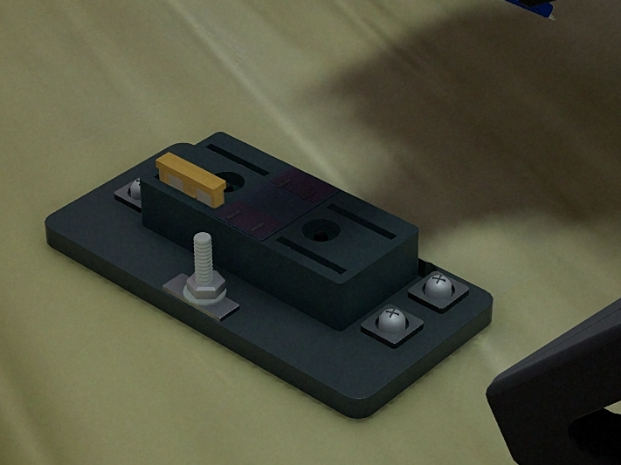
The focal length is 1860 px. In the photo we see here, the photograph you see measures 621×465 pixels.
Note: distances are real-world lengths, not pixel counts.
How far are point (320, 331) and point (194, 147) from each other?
0.206 ft

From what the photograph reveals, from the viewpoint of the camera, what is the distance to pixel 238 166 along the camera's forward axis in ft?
1.421

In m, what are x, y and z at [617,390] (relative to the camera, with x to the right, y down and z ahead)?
(0.043, 0.022, 0.263)

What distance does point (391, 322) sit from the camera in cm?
40.0

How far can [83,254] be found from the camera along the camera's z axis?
430 mm

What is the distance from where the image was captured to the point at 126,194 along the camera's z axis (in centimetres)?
44.4

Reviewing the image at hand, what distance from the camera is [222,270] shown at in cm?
42.2

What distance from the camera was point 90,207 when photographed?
44.2 centimetres

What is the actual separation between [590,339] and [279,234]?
156 millimetres

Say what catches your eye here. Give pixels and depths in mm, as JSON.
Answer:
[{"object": "orange blade fuse", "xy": [170, 172], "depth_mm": 423}]

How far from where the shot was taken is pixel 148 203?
430 mm

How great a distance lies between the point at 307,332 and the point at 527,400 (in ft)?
0.426

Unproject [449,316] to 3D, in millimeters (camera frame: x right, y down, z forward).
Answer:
(30, 18, 408)

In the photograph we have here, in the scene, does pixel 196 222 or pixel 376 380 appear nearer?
pixel 376 380

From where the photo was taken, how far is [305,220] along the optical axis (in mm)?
415

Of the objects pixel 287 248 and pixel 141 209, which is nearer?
pixel 287 248
